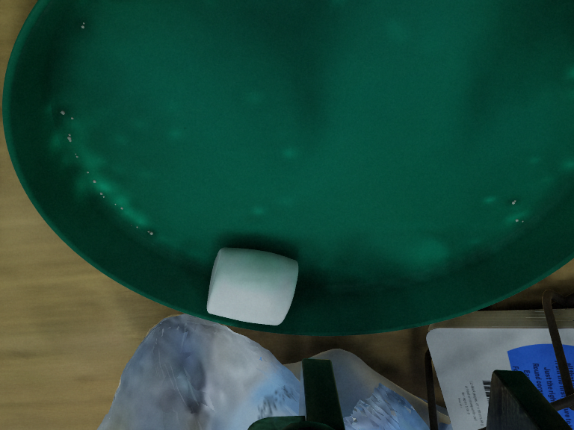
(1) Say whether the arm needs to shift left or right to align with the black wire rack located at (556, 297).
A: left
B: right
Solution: B
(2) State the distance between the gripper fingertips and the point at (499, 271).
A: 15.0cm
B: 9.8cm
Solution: B
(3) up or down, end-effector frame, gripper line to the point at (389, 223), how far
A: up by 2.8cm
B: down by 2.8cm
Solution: A
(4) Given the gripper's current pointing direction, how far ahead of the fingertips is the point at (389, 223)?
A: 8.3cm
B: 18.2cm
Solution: A
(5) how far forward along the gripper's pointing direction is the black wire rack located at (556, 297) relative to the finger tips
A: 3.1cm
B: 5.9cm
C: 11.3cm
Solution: C
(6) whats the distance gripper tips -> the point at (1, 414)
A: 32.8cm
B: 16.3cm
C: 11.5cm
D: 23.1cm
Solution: A
